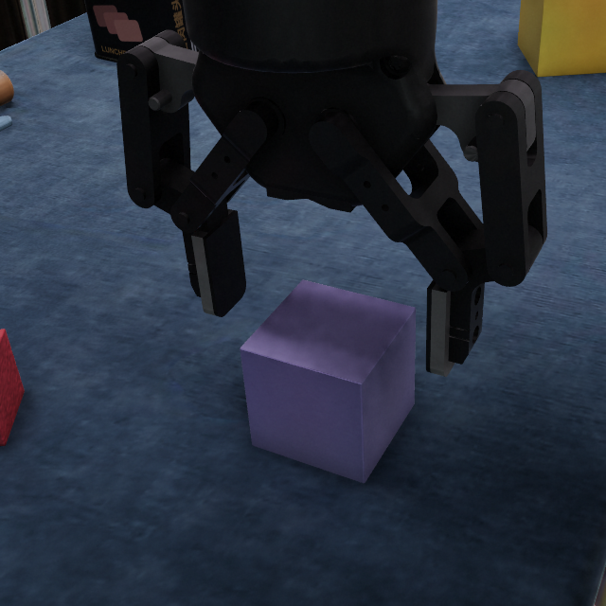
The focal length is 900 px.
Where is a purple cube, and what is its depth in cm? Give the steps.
Location: (347, 415)
Edges: (305, 463), (348, 290)
Span in the image = √((348 - 305)² + (463 - 290)²) = 178 px
True span ≈ 7.0 cm
Distance = focal length × true span / span in the image = 900 × 7.0 / 178 = 35.4 cm
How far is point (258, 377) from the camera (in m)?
0.34
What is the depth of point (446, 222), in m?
0.30
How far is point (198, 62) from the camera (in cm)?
28.8
